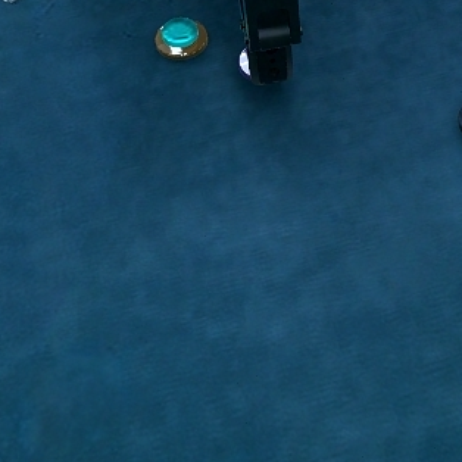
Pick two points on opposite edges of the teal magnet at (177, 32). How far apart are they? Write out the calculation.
Physical size ≈ 2.1 cm
Edges: (162, 32), (198, 32)
Apparent size = 198 - 162 = 36 px
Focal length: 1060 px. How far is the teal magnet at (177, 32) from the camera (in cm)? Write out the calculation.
Depth = focal length · physical size / apparent size = 1060 · 2.1 / 36 = 61.8 cm
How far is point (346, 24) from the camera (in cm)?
62.0
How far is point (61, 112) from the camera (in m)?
0.589
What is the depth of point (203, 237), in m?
0.533
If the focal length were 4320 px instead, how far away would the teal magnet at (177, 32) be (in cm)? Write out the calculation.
Depth = focal length · physical size / apparent size = 4320 · 2.1 / 36 = 252.0 cm
